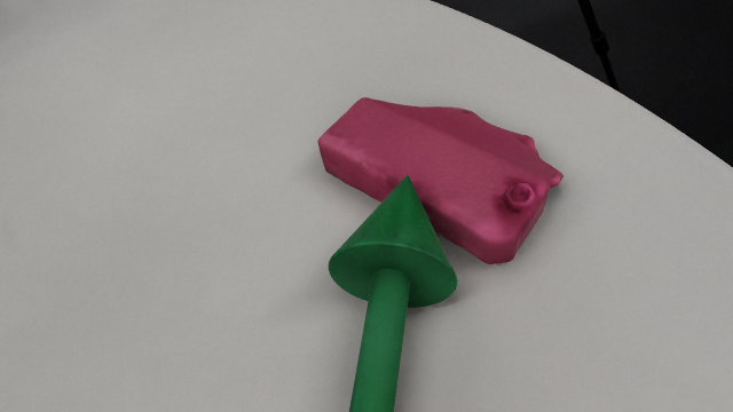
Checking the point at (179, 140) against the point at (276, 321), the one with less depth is the point at (276, 321).
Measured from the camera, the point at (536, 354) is 21.7 cm away.
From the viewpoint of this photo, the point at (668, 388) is 20.2 cm away.
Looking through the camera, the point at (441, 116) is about 27.7 cm away.
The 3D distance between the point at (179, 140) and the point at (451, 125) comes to 15.3 cm.
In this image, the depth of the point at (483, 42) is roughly 32.7 cm.
